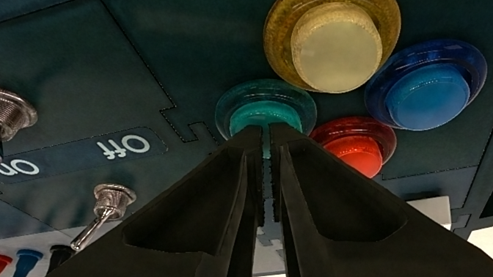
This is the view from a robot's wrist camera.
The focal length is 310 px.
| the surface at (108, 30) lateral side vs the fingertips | left |
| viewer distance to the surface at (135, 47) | 0.081 m |
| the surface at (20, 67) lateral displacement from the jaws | 0.067 m left |
